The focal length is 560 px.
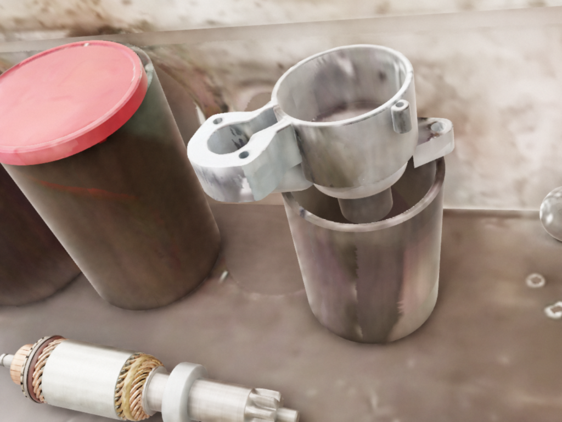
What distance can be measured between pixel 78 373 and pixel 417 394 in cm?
21.6

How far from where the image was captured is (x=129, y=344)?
0.418 meters

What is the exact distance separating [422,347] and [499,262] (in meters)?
0.091

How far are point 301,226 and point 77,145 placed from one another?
12.9cm

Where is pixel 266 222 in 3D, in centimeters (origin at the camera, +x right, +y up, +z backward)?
(-1.2, -1.0, -47.5)

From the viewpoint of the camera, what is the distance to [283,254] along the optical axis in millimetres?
449

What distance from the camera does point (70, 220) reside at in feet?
1.170

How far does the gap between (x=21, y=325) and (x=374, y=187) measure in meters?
0.312

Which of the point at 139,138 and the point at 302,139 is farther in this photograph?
the point at 139,138

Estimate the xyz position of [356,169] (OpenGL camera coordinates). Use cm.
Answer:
(3.9, 2.1, -28.9)

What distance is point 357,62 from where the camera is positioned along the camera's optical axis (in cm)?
32.3

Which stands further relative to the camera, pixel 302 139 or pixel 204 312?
pixel 204 312

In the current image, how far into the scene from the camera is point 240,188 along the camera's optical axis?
0.912 feet

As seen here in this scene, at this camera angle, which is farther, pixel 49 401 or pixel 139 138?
pixel 49 401

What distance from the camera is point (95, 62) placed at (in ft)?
1.133

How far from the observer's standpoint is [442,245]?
1.407ft

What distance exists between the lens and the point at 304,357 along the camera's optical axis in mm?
386
